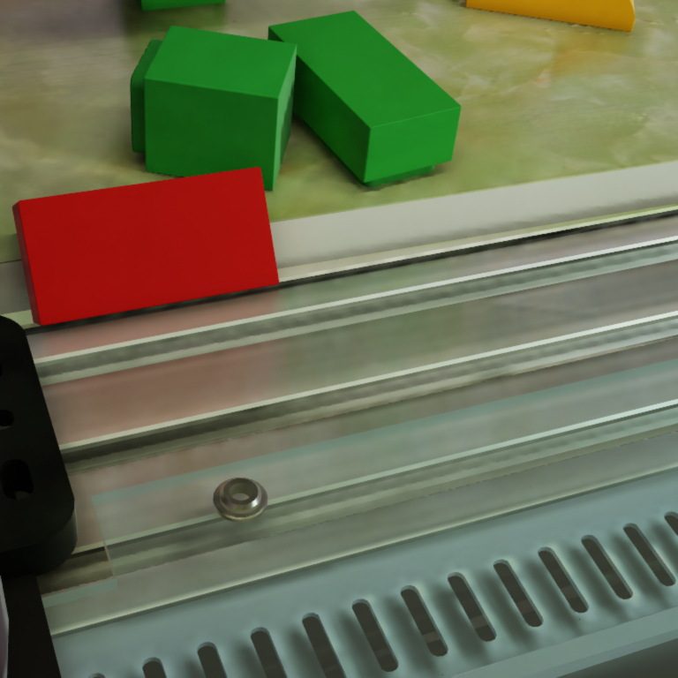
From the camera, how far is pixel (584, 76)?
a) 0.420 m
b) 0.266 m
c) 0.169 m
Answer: a
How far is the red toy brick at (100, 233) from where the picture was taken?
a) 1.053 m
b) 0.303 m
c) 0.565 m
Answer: b
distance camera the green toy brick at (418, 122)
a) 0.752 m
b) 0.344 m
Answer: b
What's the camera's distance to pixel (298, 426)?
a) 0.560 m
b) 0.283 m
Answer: b
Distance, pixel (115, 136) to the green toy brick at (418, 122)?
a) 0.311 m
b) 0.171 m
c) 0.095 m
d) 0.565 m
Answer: c
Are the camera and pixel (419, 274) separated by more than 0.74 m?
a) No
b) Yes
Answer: a
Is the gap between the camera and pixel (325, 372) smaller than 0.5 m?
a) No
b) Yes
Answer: b
